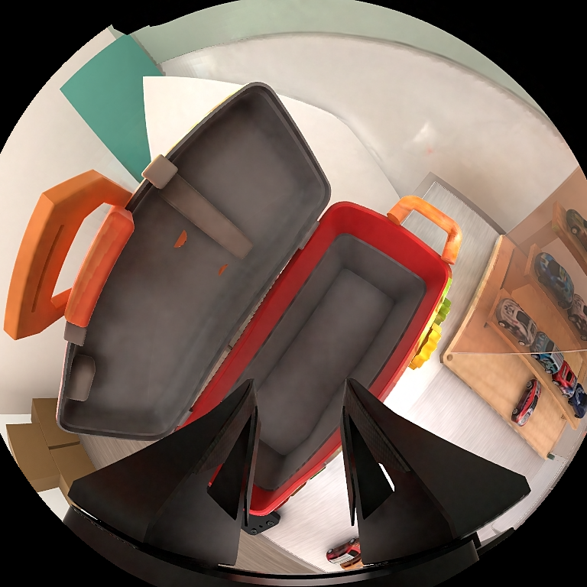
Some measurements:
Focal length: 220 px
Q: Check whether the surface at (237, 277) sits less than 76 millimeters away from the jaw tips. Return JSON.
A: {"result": false}
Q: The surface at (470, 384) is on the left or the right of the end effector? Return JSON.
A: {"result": "right"}
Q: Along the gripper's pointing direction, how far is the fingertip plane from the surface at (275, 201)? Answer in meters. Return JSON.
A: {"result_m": 0.103}
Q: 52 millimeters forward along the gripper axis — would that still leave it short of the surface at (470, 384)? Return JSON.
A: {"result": true}
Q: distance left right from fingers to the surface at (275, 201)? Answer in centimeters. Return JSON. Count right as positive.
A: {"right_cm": -1.7}
